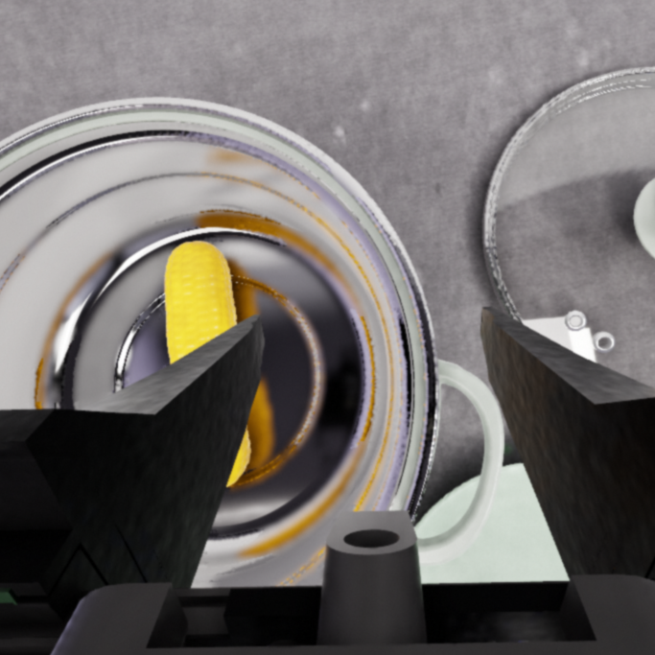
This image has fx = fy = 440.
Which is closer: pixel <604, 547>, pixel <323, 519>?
pixel <604, 547>

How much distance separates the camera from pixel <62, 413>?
67 mm

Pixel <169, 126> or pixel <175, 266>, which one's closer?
pixel <169, 126>

